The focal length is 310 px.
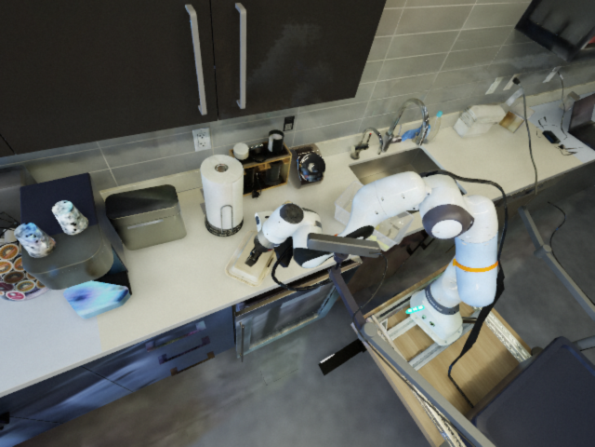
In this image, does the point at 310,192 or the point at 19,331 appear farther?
the point at 310,192

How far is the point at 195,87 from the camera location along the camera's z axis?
73.8 centimetres

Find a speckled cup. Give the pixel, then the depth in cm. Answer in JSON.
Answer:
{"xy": [38, 247], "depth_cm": 81.0}

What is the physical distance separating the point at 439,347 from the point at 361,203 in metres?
0.745

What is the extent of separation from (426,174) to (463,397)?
85.2 centimetres

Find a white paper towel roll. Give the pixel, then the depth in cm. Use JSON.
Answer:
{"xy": [216, 184], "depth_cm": 108.3}

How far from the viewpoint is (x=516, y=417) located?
940 millimetres

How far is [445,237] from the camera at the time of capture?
0.782m

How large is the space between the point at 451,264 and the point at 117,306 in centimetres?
117.8

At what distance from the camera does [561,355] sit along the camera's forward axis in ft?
3.545

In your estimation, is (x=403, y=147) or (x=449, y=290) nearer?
(x=449, y=290)

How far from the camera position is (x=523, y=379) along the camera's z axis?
3.279 ft

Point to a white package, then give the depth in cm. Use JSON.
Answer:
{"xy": [474, 127], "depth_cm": 194.3}

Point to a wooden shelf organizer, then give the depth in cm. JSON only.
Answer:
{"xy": [283, 155], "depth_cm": 139.3}

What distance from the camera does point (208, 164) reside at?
112.1 centimetres

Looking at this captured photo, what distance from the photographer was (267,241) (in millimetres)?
974

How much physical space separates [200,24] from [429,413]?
132.1 centimetres

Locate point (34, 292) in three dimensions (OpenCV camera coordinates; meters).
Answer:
(-0.904, 0.238, 1.070)

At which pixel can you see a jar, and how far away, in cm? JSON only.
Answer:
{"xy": [293, 178], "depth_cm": 148.4}

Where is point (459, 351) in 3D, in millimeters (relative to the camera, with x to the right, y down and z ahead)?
(643, 506, 1231)

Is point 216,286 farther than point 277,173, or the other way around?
point 277,173

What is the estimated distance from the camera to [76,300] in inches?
41.58
